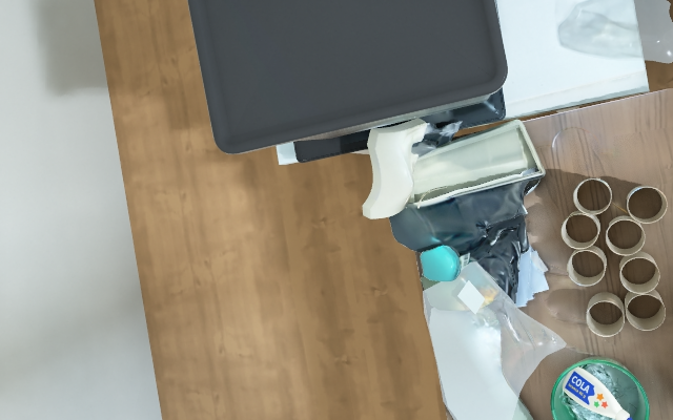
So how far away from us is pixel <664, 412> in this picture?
roughly 1.3 meters
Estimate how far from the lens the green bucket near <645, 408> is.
roughly 1.2 meters
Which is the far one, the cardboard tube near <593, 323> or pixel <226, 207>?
pixel <226, 207>
